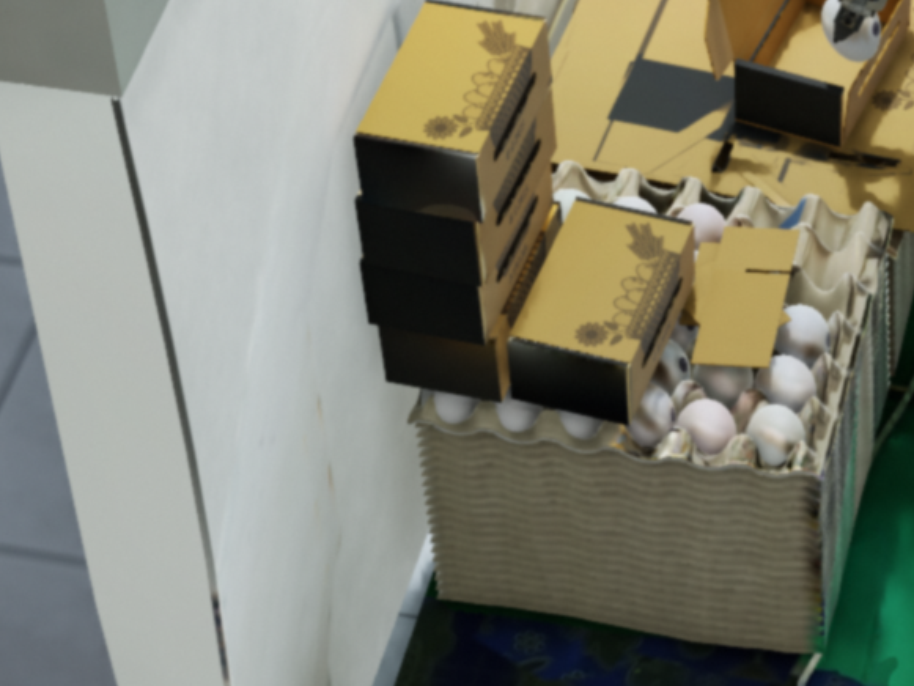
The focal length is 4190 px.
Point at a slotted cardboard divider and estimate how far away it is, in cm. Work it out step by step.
Pixel: (759, 299)
Opposite edges: (709, 288), (783, 305)
Size in the image = sqrt((783 - 709)**2 + (305 - 288)**2) = 76 px
True size ~ 5.7 cm
Depth = focal length * true size / size in the image = 4190 * 5.7 / 76 = 314.2 cm
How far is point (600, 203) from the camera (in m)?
3.046
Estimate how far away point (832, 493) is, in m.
3.048
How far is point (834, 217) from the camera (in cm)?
317.5
